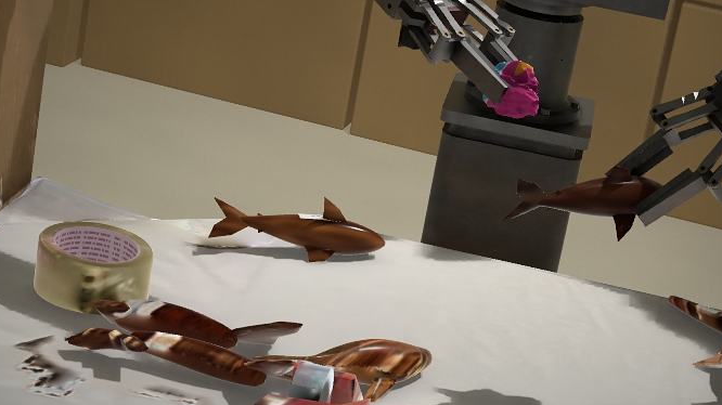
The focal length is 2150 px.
Between the small brown wooden shark near x=407, y=363 and the clear packing tape roll near x=115, y=268, the distance is 0.28 m.
Between pixel x=530, y=173 and pixel x=588, y=106, the distance is 0.15 m.
Between the dark brown wooden shark near x=611, y=199 and pixel x=479, y=100, the distance is 0.54 m.
Between pixel x=493, y=141 and pixel x=653, y=4, the distance is 0.24 m.
Between pixel x=18, y=174 and pixel x=325, y=396, the distance is 0.69 m.
Pixel x=588, y=106 and the small brown wooden shark near x=407, y=363 differ in depth, and the closer of them is the small brown wooden shark near x=407, y=363.
Out of pixel x=325, y=396 and pixel x=493, y=141, closest to the camera is pixel x=325, y=396.
The dark brown wooden shark near x=611, y=199 is at a depth of 1.91 m.
